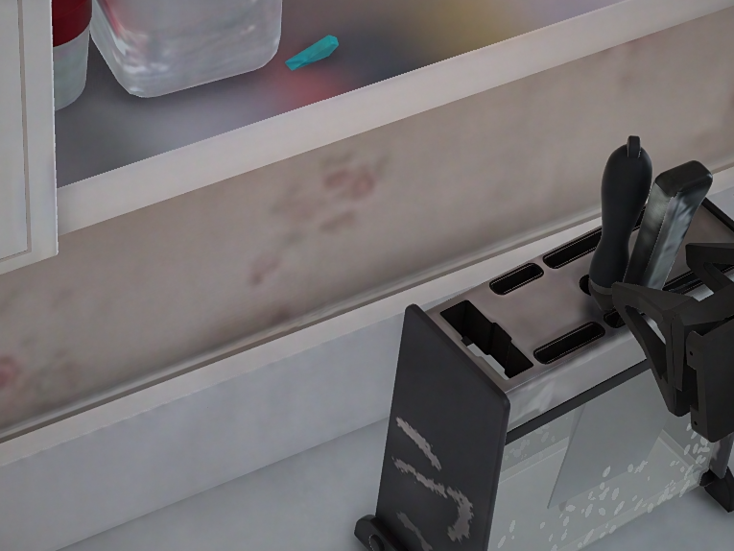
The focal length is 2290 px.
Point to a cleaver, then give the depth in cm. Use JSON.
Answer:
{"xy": [662, 204], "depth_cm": 119.8}

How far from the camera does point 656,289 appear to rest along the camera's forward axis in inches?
47.21

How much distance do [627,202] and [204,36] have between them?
0.41m

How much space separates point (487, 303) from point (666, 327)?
5.13 inches

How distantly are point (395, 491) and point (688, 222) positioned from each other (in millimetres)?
254

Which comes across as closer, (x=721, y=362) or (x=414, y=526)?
(x=721, y=362)

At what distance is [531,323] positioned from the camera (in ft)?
4.11

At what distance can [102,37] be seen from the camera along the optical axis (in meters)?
0.88

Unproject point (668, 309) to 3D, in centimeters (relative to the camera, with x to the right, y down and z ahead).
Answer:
(15.3, 1.7, 116.3)

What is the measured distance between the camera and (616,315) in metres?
1.27

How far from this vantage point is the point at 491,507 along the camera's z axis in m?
1.26

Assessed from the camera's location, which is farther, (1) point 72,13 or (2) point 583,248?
(2) point 583,248

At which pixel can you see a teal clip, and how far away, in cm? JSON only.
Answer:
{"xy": [323, 47], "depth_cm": 91.0}

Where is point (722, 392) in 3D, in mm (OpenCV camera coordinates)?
(181, 59, 1162)

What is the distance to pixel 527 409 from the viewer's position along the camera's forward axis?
48.84 inches

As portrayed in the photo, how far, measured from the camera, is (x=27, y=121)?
31.12 inches

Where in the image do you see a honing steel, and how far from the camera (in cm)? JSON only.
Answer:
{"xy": [627, 159], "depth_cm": 120.4}

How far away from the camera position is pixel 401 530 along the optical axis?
136.2 centimetres

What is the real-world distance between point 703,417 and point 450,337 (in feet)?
0.50

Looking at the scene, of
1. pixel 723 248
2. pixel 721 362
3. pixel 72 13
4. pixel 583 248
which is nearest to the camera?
pixel 72 13
